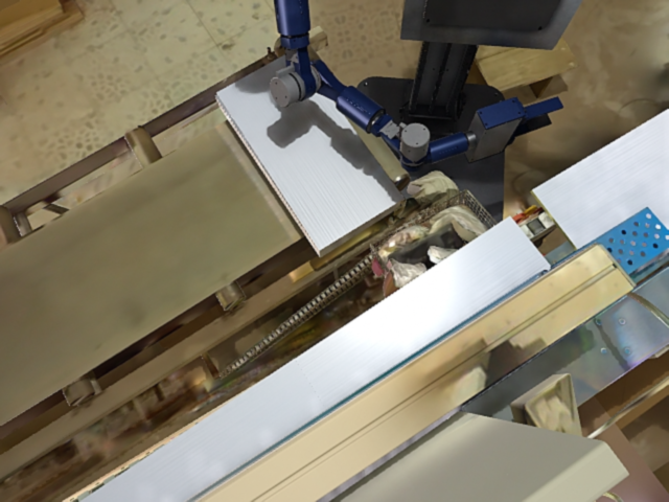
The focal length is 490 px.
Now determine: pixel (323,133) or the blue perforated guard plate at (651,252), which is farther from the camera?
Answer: pixel (323,133)
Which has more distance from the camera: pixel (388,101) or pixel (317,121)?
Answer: pixel (388,101)
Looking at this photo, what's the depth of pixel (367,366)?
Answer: 89.4 centimeters
